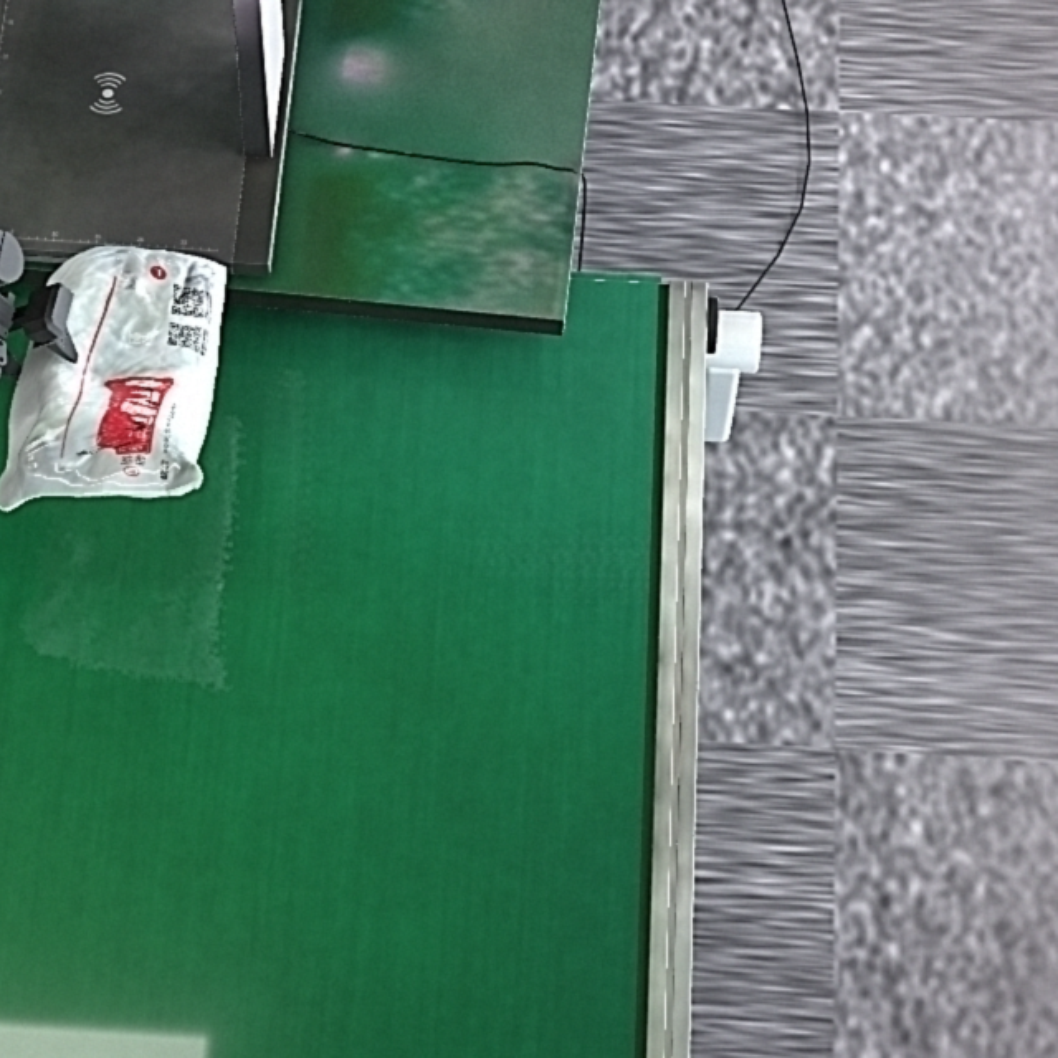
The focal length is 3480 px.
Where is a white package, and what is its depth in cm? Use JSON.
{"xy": [134, 389], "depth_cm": 380.3}
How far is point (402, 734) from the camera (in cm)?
383.9
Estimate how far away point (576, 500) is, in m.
3.963
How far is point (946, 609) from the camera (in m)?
4.679
